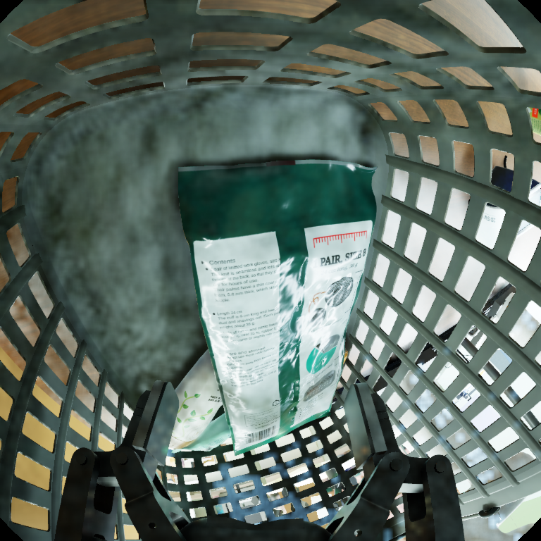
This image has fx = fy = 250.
Prompt: From the camera, how far is the grey plastic basket located at (94,225) in cm?
Response: 12.2 cm.

Prompt: Is the camera more than 4 cm away from the point at (485,203)?
Response: Yes.

Prompt: Nearer to camera: the point at (342,325), or the point at (99,202)?
Response: The point at (99,202).

Prompt: Find the distance between the point at (231,141) and the camera. Measure in cm.
Response: 12.6 cm.

Prompt: Estimate depth: the point at (38,204). Measure in cm.
Response: 9.7 cm.

